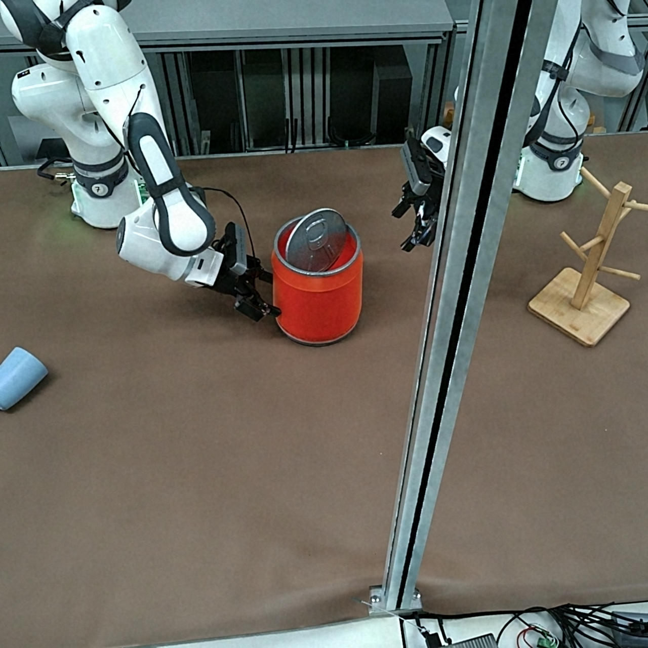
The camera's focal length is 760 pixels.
the wooden mug tree at pixel x=589, y=302 depth value (feet): 5.4
distance camera to the surface at x=104, y=496 (feet): 4.5
camera-to-orange container at pixel x=315, y=316 distance (feet): 4.9
farther from lens, the surface at x=535, y=263 or the blue cup at pixel x=26, y=373: surface at x=535, y=263
more distant of the surface at x=284, y=388 / the surface at x=276, y=42: surface at x=276, y=42
the surface at x=40, y=75 depth (feet): 4.9
depth order the surface at x=447, y=261 vs the surface at x=501, y=444 - farther: surface at x=501, y=444
estimated 3D distance, the wooden mug tree at pixel x=589, y=302 to the orange container at pixel x=315, y=316 (feet): 2.0
